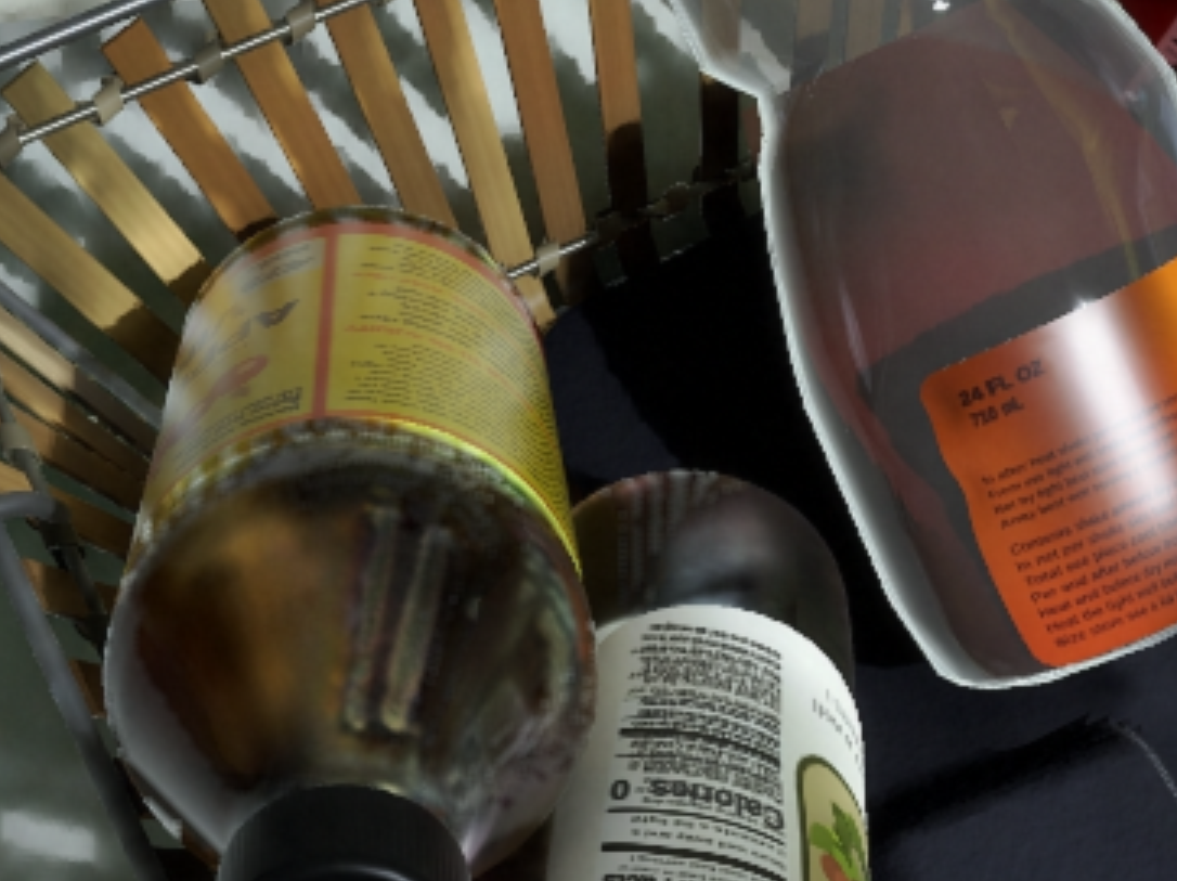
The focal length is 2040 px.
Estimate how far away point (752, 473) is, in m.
0.407
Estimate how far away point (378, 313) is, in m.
0.323
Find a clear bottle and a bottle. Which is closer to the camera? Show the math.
Clear bottle: pixel (951, 112), depth ≈ 33.3 cm
Bottle: pixel (440, 651), depth ≈ 26.0 cm
Depths: 26.0 < 33.3
Closer to the camera: bottle
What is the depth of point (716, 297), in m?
0.422
